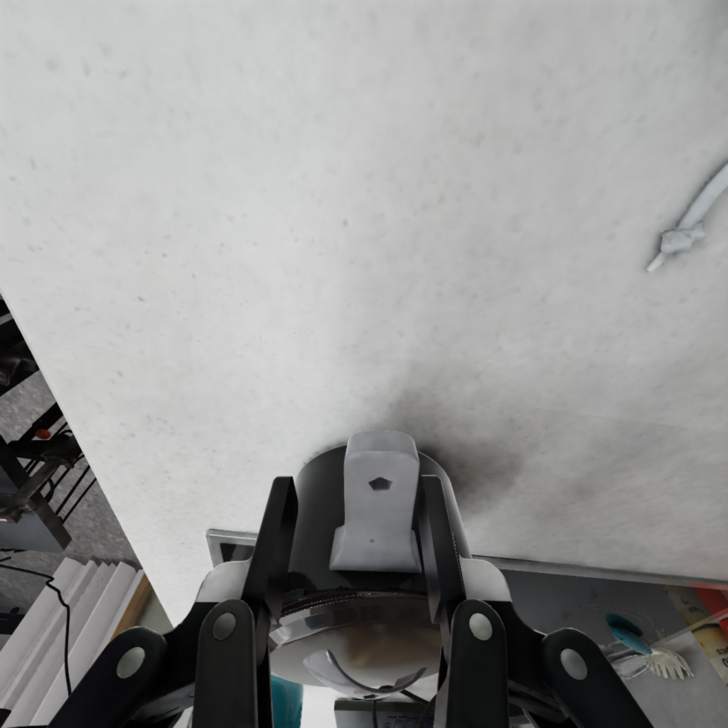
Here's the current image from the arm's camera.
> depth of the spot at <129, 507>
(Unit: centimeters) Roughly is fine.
24
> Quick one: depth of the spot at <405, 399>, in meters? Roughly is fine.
0.17
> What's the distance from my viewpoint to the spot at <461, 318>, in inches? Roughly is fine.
6
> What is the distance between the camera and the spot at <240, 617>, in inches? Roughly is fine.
3
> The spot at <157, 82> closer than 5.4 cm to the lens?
nope
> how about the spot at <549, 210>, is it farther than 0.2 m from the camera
nope
